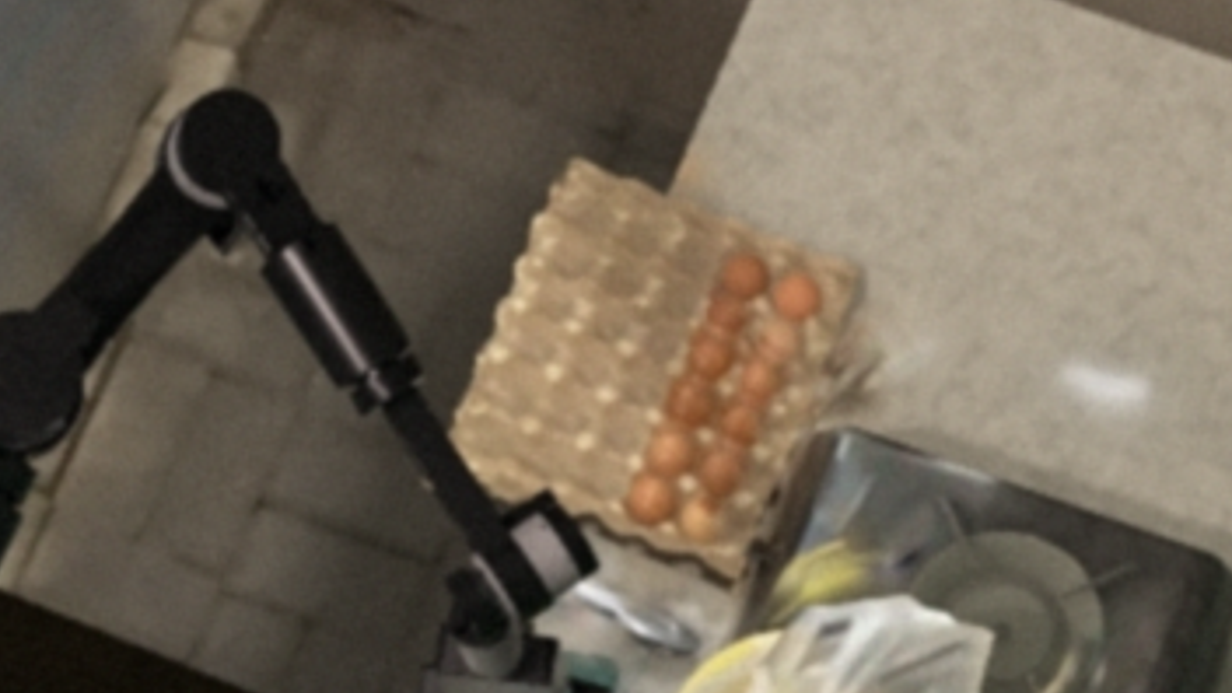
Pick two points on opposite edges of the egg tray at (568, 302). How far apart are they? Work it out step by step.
Actual size ≈ 28.7 cm
Edge pixels: (497, 309), (797, 432)
Size in pixels = √((797 − 497)² + (432 − 309)²) = 324 px
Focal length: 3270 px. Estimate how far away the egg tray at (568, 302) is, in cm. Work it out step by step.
Depth = focal length × actual size / size in pixels = 3270 × 28.7 / 324 = 289.7 cm
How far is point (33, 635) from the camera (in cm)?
118.6
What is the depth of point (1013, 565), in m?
2.706
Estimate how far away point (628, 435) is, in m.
2.870
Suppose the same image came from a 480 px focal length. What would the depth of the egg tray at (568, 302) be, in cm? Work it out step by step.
Depth = focal length × actual size / size in pixels = 480 × 28.7 / 324 = 42.5 cm
